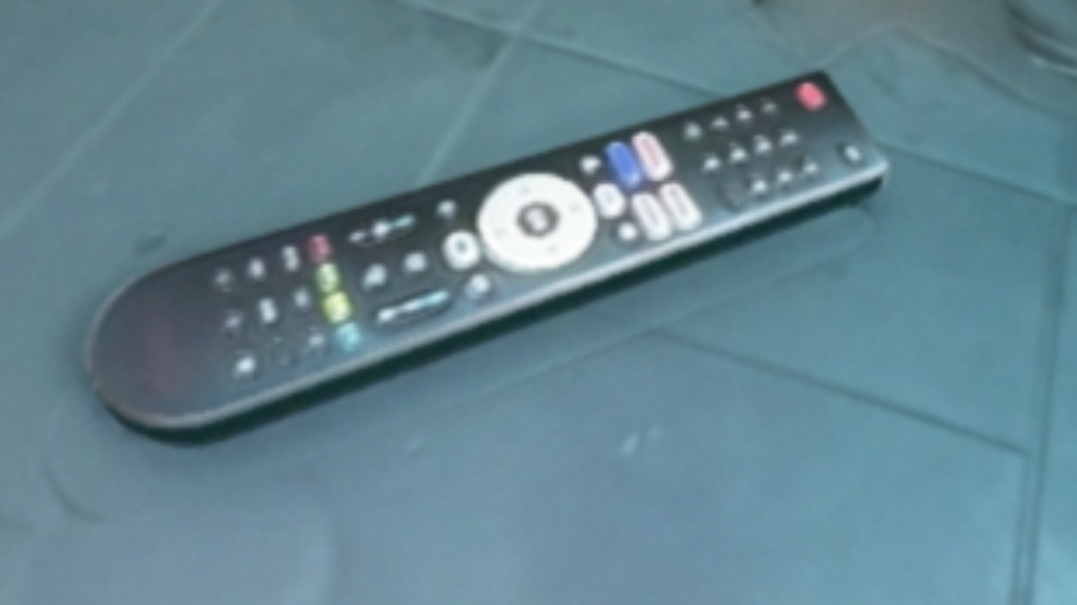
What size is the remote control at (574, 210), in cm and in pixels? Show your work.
Physical size ≈ 21.8 cm
Opposite edges: (97, 389), (850, 108)
Size in pixels = sqrt((850 - 97)^2 + (389 - 108)^2) = 804 px
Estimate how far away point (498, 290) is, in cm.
32.2
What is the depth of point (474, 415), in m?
0.32
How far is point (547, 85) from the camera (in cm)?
40.2
